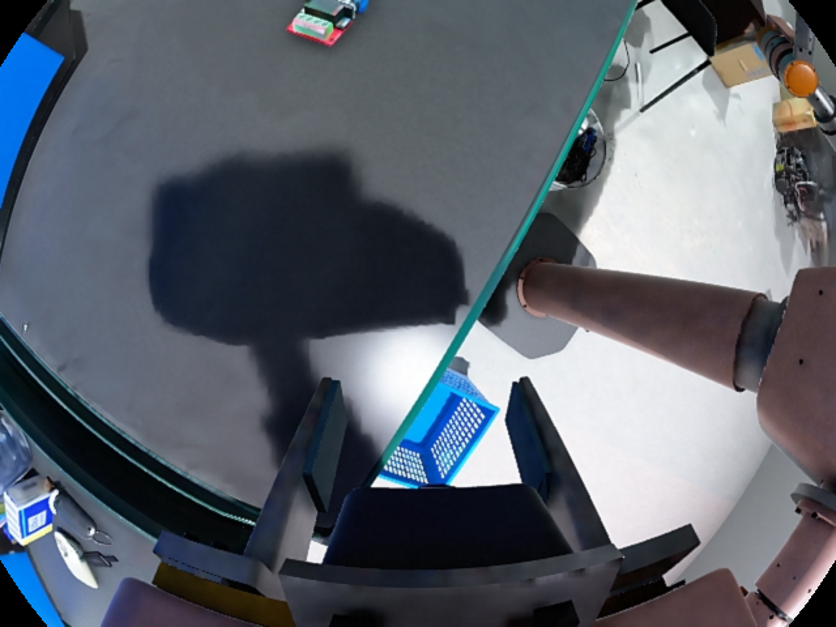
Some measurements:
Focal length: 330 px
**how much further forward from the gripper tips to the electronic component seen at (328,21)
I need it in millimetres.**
92

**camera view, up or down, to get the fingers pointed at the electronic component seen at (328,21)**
up

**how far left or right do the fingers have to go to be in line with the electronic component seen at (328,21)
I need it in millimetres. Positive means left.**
52

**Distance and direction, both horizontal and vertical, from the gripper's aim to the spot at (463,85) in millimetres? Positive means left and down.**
-22, -130

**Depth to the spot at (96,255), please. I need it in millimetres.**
136

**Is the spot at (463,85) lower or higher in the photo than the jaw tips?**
higher

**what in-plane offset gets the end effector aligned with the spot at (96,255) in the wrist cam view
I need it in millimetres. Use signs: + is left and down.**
202, -56

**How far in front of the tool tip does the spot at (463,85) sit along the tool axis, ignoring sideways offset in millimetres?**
104

